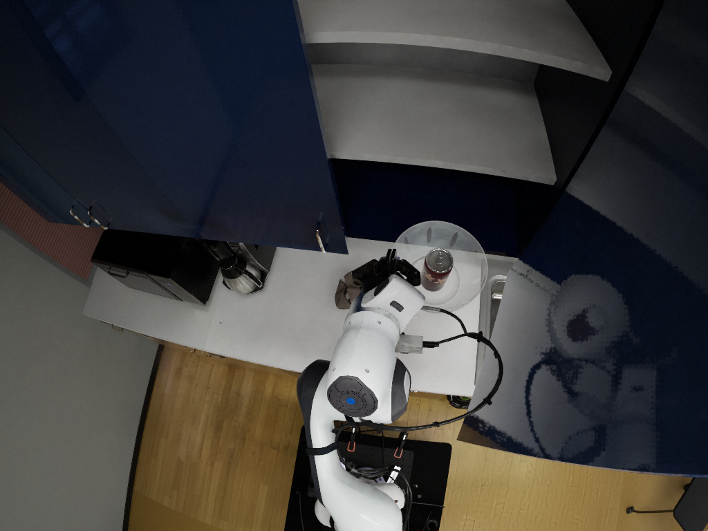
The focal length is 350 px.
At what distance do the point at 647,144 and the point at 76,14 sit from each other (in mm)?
738

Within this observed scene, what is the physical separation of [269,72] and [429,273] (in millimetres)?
458

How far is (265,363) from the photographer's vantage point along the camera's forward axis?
4.497 feet

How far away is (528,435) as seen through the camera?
0.344 m

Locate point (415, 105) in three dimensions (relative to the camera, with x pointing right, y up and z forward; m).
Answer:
(0.127, 0.330, 0.670)

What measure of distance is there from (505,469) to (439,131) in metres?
2.070

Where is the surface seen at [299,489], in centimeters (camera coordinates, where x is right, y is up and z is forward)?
(-21.3, -88.0, 118.8)

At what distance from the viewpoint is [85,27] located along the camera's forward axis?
13.01 inches

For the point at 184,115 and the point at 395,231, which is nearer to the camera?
the point at 184,115

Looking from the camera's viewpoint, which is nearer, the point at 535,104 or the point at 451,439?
the point at 535,104

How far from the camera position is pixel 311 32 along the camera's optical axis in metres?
0.404

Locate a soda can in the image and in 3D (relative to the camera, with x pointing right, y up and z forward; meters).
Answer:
(439, 258), at (0.166, 0.014, 0.673)

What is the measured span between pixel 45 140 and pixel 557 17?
43.64 inches

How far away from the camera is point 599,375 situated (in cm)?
24.7

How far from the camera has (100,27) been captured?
0.336 m

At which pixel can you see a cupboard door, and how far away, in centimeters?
(63, 121), 53.3 centimeters

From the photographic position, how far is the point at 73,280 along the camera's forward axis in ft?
4.810

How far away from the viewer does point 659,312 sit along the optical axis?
0.187m

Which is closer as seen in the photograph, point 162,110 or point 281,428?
point 162,110
